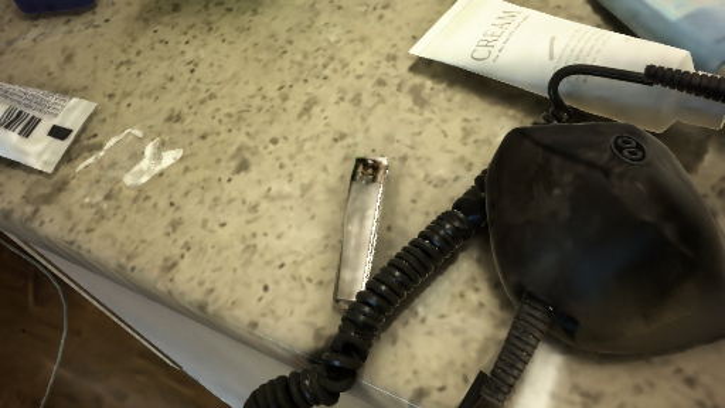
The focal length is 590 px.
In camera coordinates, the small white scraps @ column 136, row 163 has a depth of 234 millimeters.
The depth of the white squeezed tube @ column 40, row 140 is 241 millimeters.
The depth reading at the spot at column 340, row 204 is 215 millimeters.
